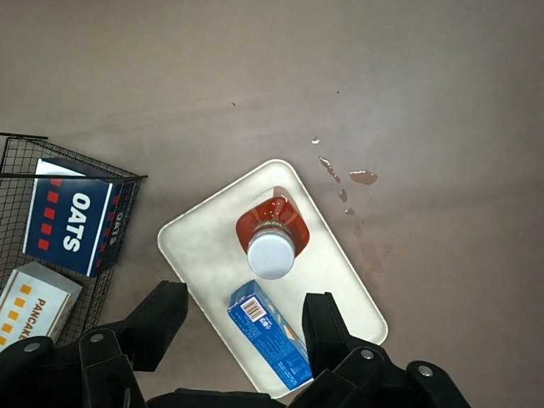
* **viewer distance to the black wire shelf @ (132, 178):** 41.0 centimetres
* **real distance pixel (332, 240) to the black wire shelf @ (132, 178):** 33.3 centimetres
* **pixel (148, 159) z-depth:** 45.7 centimetres
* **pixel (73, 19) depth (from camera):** 42.8 centimetres
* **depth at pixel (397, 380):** 9.3 centimetres
